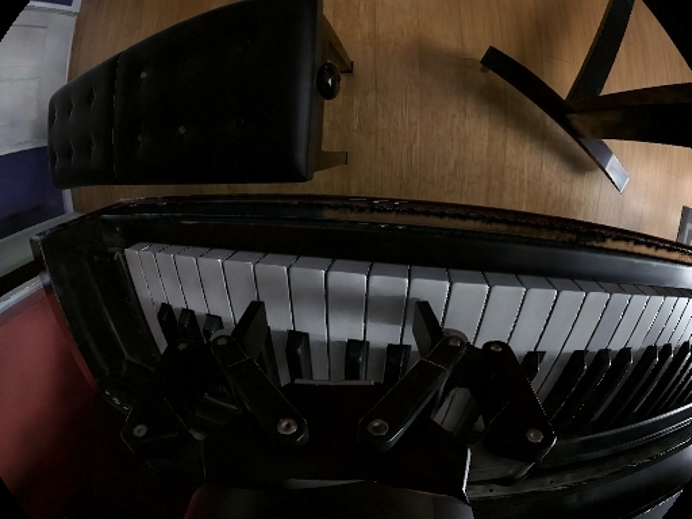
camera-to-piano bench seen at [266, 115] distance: 0.379 m.
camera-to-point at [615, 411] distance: 0.150 m.
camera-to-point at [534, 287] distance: 0.142 m.
